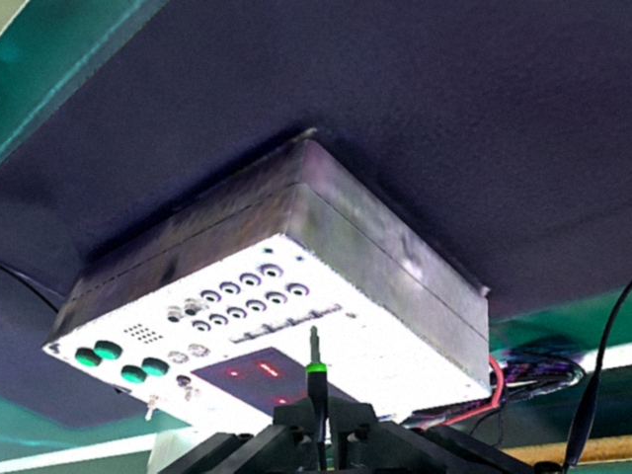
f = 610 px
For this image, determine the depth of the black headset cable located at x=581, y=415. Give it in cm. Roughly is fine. Somewhere near 26 centimetres.
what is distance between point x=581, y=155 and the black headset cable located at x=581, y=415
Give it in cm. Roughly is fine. I'd say 12 centimetres.
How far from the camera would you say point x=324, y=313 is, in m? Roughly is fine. The depth is 0.30 metres.
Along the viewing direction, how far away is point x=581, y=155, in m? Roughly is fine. Its depth is about 0.29 metres.
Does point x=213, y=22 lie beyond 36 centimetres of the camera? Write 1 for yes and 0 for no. 0
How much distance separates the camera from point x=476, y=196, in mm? Roughly 320 millimetres from the viewpoint.
